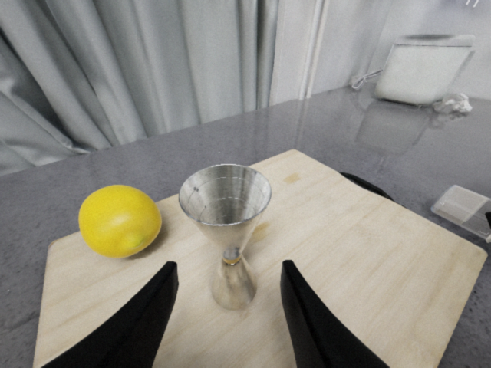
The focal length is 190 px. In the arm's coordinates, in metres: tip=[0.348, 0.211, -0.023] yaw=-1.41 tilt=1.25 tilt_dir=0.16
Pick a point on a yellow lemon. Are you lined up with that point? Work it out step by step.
Yellow lemon: pixel (102, 225)
Going straight down, the gripper lands at: (233, 302)
Gap right in the picture ~ -0.107 m
Gap up in the picture ~ 0.042 m
Picture right, in the arm's axes = (cos(yaw), sin(yaw)) = (cos(-1.41), sin(-1.41)) = (0.160, -0.987)
Picture up, in the arm's axes = (-sin(yaw), cos(yaw)) = (0.987, 0.160)
Move = gap right * picture right + gap up * picture up = -0.107 * (0.160, -0.987) + 0.042 * (0.987, 0.160) = (0.024, 0.112) m
Goal = tip + move = (0.348, 0.211) + (0.024, 0.112) = (0.372, 0.323) m
Length of the move = sqrt(0.024**2 + 0.112**2) = 0.115 m
Lined up (within 0.02 m)? 0.115 >= 0.02, so no
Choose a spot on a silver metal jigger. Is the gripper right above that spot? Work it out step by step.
Silver metal jigger: pixel (244, 192)
Going straight down, the gripper lands at: (233, 302)
Gap right in the picture ~ 0.010 m
Gap up in the picture ~ 0.034 m
Picture right, in the arm's axes = (cos(yaw), sin(yaw)) = (cos(-1.41), sin(-1.41)) = (0.160, -0.987)
Picture up, in the arm's axes = (-sin(yaw), cos(yaw)) = (0.987, 0.160)
Move = gap right * picture right + gap up * picture up = 0.010 * (0.160, -0.987) + 0.034 * (0.987, 0.160) = (0.035, -0.004) m
Goal = tip + move = (0.348, 0.211) + (0.035, -0.004) = (0.383, 0.207) m
Length of the move = sqrt(0.035**2 + (-0.004)**2) = 0.035 m
Lined up (within 0.02 m)? 0.035 >= 0.02, so no
